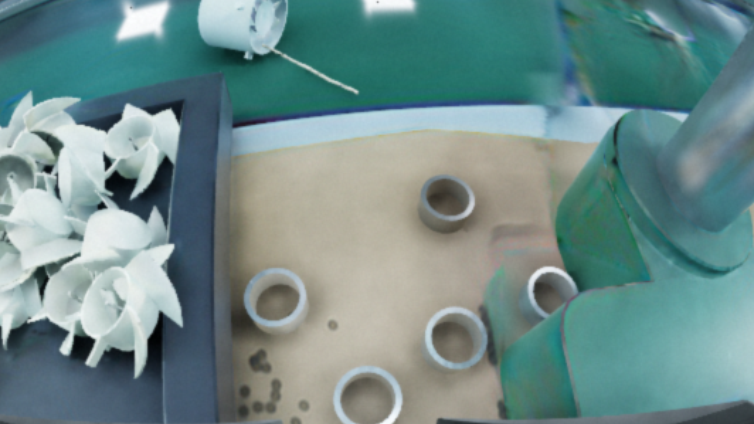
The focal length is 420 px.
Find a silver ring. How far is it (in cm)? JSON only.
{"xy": [343, 382], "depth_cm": 14.2}
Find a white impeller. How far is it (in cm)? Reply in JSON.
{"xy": [7, 207], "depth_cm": 13.7}
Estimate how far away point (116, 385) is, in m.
0.135
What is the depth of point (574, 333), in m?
0.107
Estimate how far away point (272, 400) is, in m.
0.150
